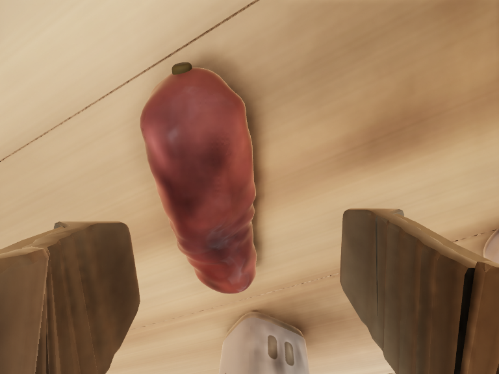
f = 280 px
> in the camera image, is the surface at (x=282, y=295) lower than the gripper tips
Yes
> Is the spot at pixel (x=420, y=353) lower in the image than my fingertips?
Yes
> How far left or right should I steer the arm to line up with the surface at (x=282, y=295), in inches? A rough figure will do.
1 inch right
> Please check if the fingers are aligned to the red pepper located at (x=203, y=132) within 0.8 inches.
No
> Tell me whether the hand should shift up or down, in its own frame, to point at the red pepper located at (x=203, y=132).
Up
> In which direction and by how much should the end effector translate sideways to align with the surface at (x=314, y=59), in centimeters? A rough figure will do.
3 centimeters right
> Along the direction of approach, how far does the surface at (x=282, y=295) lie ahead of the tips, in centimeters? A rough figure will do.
10 centimeters
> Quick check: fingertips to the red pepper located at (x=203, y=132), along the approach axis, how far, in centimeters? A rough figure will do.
2 centimeters
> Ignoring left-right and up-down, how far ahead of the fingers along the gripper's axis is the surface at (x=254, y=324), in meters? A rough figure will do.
0.09 meters
